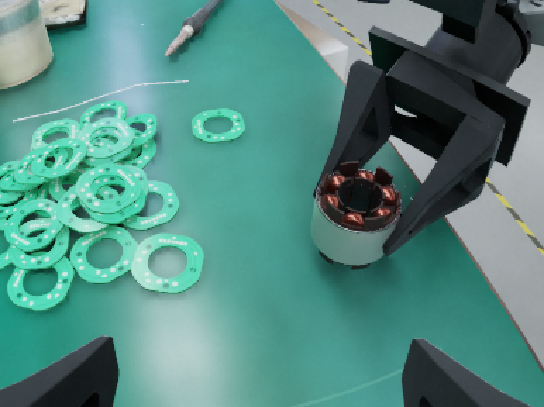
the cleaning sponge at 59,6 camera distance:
48 cm
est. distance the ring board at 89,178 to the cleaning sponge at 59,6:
32 cm
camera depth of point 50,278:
25 cm
